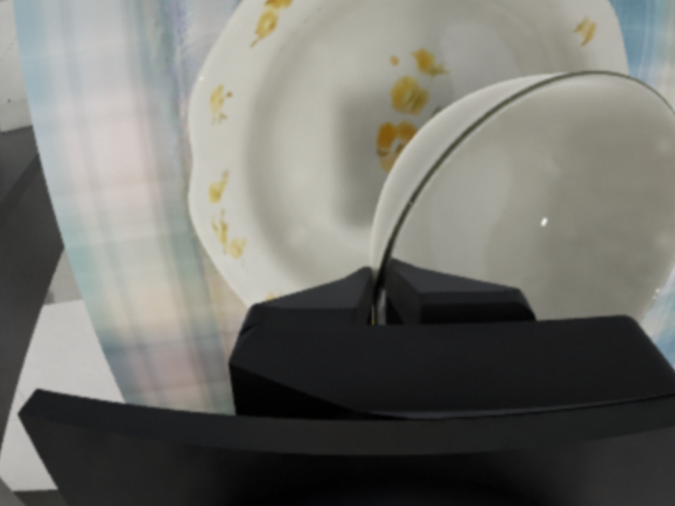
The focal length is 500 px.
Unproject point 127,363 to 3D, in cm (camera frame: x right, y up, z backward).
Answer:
(-12.2, -6.5, -26.9)

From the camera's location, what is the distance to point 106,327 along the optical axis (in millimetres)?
253

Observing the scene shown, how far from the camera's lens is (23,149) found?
528mm

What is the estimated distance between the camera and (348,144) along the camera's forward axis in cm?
22.7

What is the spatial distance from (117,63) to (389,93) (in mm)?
122

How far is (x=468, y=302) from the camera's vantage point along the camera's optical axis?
0.257ft

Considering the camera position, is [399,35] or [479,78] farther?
[479,78]

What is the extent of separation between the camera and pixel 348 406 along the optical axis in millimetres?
69

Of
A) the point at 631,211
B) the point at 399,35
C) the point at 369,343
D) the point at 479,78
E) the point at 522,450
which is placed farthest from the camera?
the point at 479,78

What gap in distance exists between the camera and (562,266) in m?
0.207

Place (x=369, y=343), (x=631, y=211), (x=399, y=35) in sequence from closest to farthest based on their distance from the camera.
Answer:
1. (x=369, y=343)
2. (x=631, y=211)
3. (x=399, y=35)

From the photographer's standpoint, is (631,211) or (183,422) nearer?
(183,422)

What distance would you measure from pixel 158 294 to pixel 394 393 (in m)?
0.207

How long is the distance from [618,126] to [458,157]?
2.52 inches

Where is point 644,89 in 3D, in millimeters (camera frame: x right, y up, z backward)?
(91, 47, -123)

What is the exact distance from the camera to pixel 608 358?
0.067m

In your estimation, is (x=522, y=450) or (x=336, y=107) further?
(x=336, y=107)

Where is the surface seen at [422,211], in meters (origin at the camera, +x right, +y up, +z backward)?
(0.034, 0.016, -0.197)

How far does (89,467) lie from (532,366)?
0.066 meters

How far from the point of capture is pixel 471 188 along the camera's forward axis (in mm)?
201

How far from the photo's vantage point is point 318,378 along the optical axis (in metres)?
0.072

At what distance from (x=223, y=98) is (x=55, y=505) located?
68.09 inches
